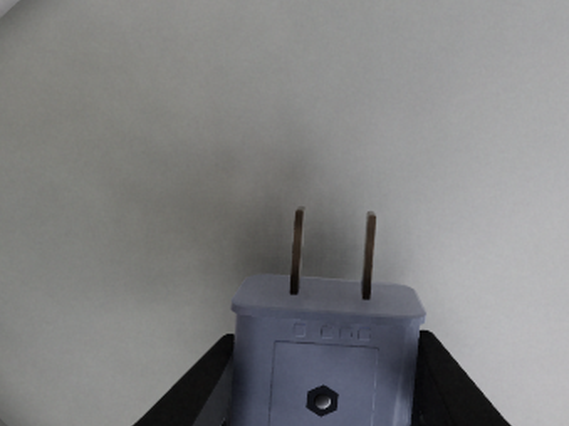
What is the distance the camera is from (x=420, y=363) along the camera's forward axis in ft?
0.326

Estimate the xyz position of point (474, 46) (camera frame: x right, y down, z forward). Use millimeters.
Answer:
(38, -33, 112)

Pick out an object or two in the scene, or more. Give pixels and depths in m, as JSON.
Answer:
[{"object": "plug adapter", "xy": [343, 349], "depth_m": 0.099}]

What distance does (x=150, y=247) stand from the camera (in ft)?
0.431

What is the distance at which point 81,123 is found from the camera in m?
0.125

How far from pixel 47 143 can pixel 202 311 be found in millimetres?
48

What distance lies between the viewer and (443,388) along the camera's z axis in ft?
0.277

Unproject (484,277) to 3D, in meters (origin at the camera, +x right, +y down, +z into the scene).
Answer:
(0.044, 0.014, 0.126)

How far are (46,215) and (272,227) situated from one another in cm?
4.8

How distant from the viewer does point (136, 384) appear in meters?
0.142

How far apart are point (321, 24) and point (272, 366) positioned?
0.212 feet

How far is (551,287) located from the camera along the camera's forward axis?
126mm

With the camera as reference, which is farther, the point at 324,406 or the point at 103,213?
the point at 103,213

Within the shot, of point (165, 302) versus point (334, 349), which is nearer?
point (334, 349)

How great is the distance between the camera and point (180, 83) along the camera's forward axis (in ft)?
0.395

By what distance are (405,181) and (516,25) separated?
0.127ft

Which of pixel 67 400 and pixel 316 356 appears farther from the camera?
pixel 67 400

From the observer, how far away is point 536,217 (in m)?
0.121
